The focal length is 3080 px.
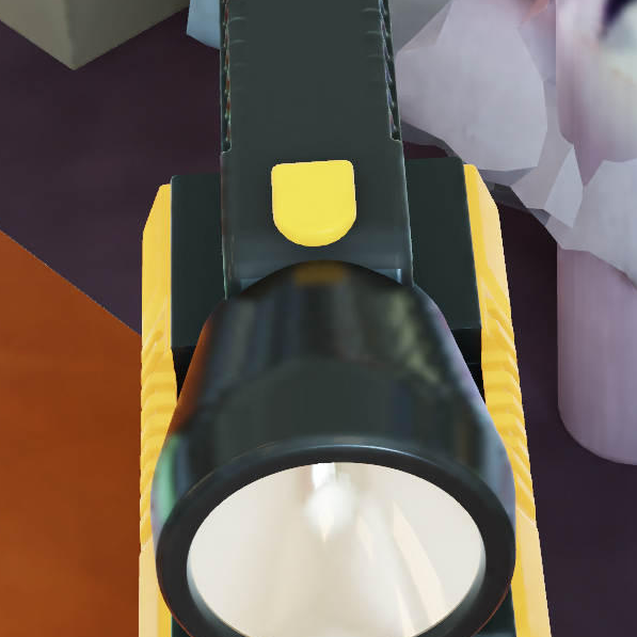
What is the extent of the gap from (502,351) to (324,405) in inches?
4.45

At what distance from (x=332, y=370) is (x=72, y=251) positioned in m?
1.894

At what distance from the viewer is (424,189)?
0.592m

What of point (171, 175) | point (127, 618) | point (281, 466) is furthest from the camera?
point (171, 175)

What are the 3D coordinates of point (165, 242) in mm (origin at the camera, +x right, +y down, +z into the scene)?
(-29, -14, 587)

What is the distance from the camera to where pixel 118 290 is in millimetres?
2310

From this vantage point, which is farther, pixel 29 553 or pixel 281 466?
pixel 29 553

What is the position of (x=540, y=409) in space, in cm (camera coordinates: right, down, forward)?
(15.7, 6.4, 219.0)

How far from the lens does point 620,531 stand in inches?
82.56

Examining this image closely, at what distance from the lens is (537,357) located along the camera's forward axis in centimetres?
223.0

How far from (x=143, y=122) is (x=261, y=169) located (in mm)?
1961

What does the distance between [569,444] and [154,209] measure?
5.186 ft

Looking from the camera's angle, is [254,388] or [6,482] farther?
[6,482]

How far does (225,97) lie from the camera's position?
1.740 ft

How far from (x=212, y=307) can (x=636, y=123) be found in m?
1.383

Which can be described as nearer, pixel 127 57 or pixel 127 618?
pixel 127 618

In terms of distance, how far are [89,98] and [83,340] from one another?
67.76 inches

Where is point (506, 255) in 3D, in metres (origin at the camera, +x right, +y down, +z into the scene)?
(0.141, -0.047, 2.315)

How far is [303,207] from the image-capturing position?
0.496m

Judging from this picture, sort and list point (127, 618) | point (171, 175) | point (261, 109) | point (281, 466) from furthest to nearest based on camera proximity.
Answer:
point (171, 175), point (127, 618), point (261, 109), point (281, 466)

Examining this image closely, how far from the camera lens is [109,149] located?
7.990 ft

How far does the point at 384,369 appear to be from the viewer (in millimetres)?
465

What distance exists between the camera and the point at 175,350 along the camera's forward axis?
564 millimetres
